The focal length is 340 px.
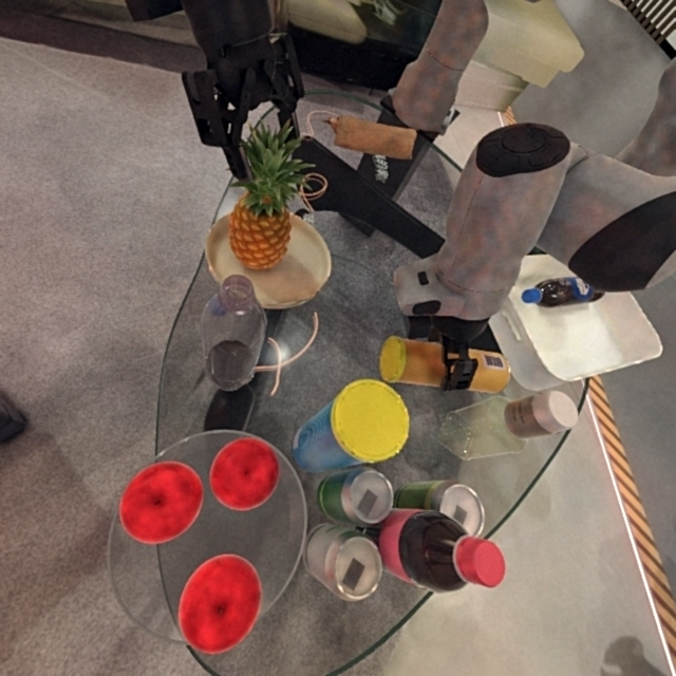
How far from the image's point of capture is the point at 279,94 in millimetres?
367

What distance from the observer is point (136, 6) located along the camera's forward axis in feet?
0.975

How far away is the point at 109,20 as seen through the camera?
1228 millimetres

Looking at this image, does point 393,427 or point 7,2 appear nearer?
point 393,427

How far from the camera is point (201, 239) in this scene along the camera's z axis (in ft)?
3.222

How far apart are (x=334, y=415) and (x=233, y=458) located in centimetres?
14.7

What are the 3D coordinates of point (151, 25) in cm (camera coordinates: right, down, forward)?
(-71.3, -119.4, 128.7)

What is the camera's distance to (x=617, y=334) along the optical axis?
2.477ft

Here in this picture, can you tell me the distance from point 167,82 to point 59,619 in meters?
1.527

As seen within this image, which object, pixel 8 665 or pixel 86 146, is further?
pixel 86 146

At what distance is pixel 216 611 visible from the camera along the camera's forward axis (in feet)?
1.010

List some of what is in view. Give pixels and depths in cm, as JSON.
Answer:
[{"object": "silver can", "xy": [341, 571], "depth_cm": 31.2}, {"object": "red apple", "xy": [221, 606], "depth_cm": 31.3}, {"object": "green can", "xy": [342, 503], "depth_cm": 34.4}, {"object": "pineapple", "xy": [267, 204], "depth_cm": 43.8}]

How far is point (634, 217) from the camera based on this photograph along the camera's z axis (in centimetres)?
27.5

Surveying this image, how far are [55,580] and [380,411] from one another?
0.734 metres

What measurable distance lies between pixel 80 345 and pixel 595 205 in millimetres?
957

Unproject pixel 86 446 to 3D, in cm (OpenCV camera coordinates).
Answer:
(-52.6, 22.6, 70.2)

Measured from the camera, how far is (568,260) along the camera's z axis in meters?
0.330

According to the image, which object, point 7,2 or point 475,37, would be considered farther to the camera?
point 7,2
